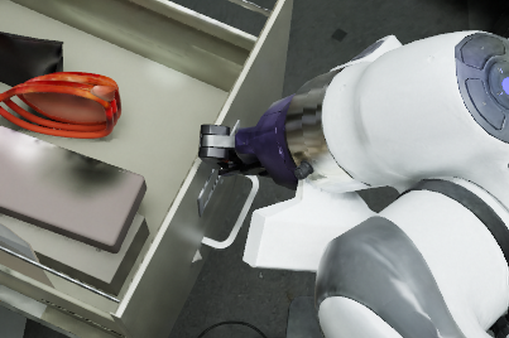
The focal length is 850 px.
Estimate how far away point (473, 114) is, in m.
0.47
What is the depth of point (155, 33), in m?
1.01
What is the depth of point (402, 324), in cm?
45.9
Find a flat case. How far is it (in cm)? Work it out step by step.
Location: (27, 175)
Endpoints: (48, 230), (75, 152)
Span in pixels = √((75 - 48)² + (230 - 152)²) = 83 px
Actual span ≈ 8.6 cm
Depth = focal length × actual span / span in pixels = 850 × 8.6 / 83 = 88.1 cm
